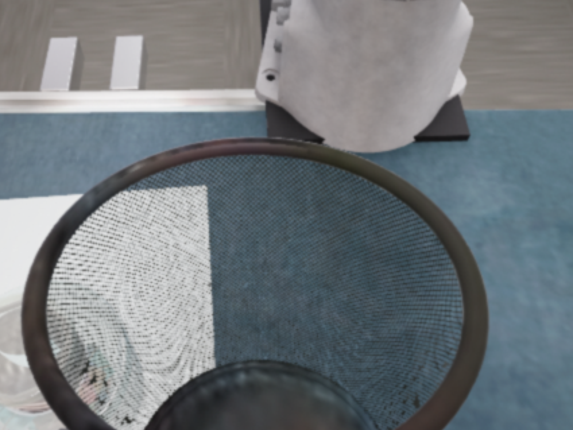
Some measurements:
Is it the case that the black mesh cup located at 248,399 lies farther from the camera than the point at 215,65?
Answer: Nope
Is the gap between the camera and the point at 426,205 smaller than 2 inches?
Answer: Nope
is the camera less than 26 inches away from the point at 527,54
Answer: Nope
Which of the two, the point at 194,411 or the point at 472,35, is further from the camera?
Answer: point at 472,35
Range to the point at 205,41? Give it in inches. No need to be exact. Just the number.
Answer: 63
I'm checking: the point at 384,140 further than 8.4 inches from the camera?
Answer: Yep
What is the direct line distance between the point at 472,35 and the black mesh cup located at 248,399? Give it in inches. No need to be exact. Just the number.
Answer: 65
